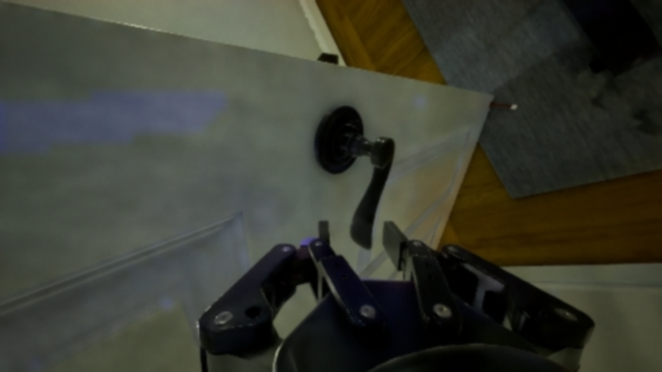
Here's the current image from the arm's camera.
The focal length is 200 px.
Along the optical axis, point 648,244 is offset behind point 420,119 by 31.0 cm.
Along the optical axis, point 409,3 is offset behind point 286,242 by 69.8 cm.
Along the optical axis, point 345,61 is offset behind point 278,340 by 111.8 cm.
